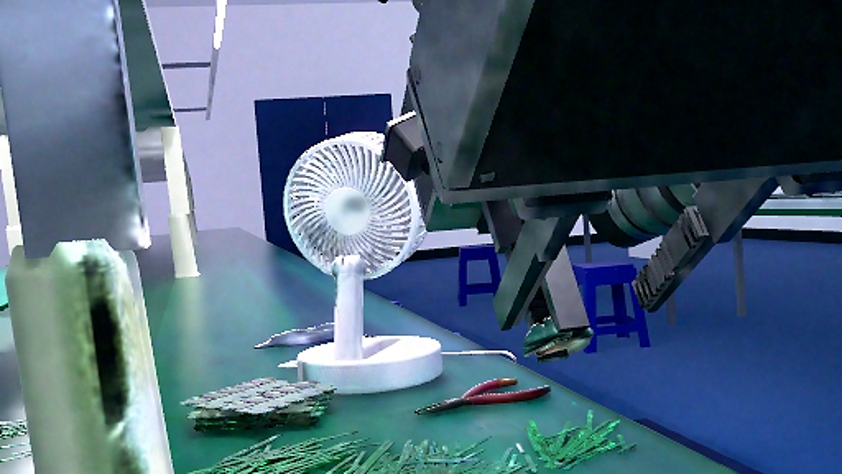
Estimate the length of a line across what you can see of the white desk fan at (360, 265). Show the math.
True span ≈ 26.0 cm
Endpoints: (360, 131), (360, 393)
Apparent span = 393 - 131 = 262 px
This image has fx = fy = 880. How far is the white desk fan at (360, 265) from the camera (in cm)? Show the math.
Distance from the camera = focal length * true span / apparent span = 880 * 26.0 / 262 = 87.3 cm
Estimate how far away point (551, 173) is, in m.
0.215
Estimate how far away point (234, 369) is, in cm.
105.1
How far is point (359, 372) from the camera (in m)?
0.864
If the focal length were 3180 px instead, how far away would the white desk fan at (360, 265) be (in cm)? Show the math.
Distance from the camera = focal length * true span / apparent span = 3180 * 26.0 / 262 = 315.6 cm
